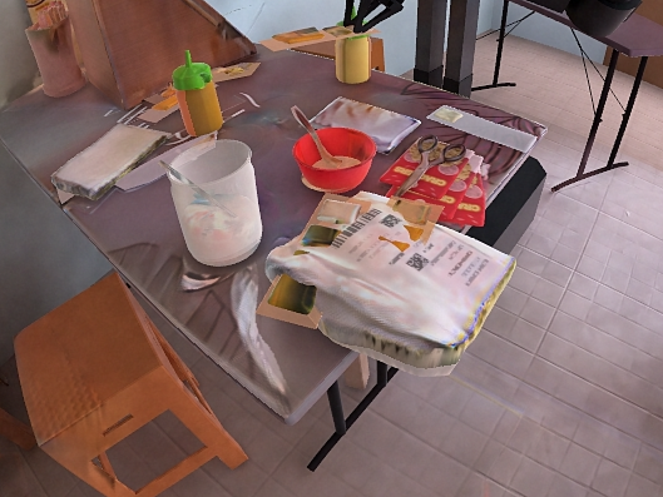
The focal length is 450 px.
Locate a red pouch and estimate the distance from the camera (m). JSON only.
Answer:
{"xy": [455, 197], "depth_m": 0.532}

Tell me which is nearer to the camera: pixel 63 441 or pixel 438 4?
pixel 63 441

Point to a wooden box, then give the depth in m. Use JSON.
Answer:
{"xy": [117, 39], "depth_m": 0.716}

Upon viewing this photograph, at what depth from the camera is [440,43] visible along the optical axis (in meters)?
1.109

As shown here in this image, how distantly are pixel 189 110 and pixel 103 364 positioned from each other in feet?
1.500

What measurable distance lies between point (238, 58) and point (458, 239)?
71.8 centimetres

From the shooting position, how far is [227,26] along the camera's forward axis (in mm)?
861

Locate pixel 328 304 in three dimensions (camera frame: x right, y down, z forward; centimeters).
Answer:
(-0.2, 4.9, 39.1)

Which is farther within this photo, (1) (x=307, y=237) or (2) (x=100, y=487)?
(2) (x=100, y=487)

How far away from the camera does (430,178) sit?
0.558 metres

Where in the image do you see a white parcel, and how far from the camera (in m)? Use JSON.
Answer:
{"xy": [395, 318], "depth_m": 0.365}

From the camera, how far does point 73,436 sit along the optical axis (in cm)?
64.4

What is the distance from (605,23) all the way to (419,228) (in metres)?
0.463

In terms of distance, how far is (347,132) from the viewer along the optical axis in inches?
22.95

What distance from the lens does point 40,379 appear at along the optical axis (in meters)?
0.693

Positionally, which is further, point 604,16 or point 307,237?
point 604,16

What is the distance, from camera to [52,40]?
2.737 ft

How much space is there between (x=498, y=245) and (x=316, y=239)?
0.894 metres

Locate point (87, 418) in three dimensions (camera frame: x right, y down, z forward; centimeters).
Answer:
(-42.1, 28.0, 64.9)

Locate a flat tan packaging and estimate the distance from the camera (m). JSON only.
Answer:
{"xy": [295, 306], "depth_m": 0.392}

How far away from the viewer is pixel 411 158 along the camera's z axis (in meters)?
0.592
